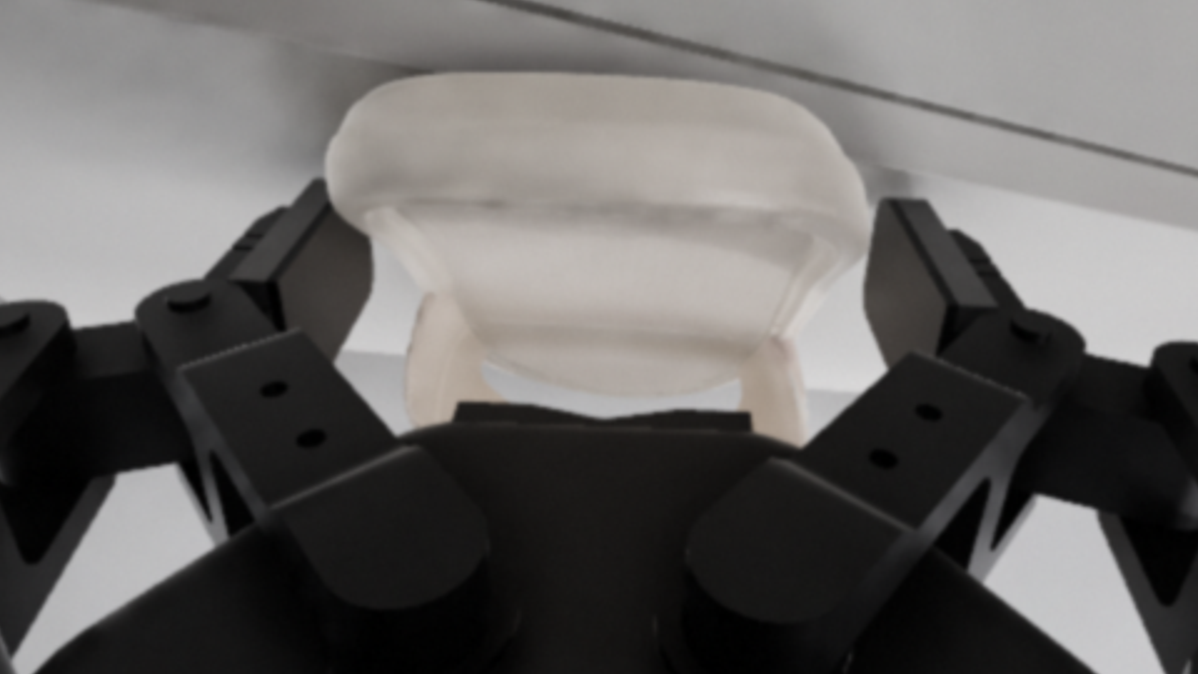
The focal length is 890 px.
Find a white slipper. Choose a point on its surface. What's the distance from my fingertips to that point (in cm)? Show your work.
Where the fingertips would meet: at (620, 224), depth ~ 15.6 cm
White slipper: at (607, 260), depth ~ 16.5 cm
Forward = object depth - fingertip depth = 16.5 - 15.6 = 0.9 cm
Right of the fingertips ~ -0.3 cm
Down from the fingertips ~ 0.6 cm
Total distance = sqrt(forward**2 + right**2 + down**2) = sqrt(0.9**2 + (-0.3)**2 + 0.6**2) = 1.1 cm
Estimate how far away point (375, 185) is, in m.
0.101
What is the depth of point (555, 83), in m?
0.098
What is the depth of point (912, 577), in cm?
7.3
